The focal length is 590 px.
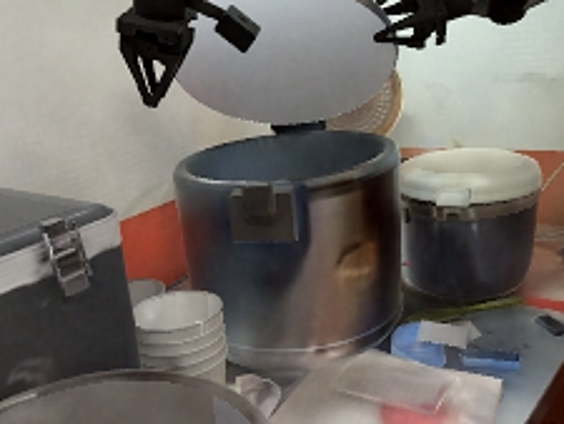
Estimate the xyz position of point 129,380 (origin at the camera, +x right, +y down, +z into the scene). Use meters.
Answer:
(-0.157, 0.172, 0.577)

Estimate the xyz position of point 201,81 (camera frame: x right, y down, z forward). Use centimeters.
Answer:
(-14.7, -22.5, 106.1)

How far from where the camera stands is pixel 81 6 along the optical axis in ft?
3.613

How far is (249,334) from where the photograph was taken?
92.9cm

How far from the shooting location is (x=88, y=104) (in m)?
1.128

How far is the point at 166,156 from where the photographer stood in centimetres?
129.6

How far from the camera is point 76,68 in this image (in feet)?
3.613

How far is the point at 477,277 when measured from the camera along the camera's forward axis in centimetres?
108.0

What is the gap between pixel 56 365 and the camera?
0.633m

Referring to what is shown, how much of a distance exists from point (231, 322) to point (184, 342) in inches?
7.85

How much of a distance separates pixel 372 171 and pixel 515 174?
0.303 metres

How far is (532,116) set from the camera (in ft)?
4.575

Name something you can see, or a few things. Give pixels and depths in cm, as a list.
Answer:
- flat rectangular sheet (402, 377): 84.8 cm
- rice cooker pot (454, 237): 106.3 cm
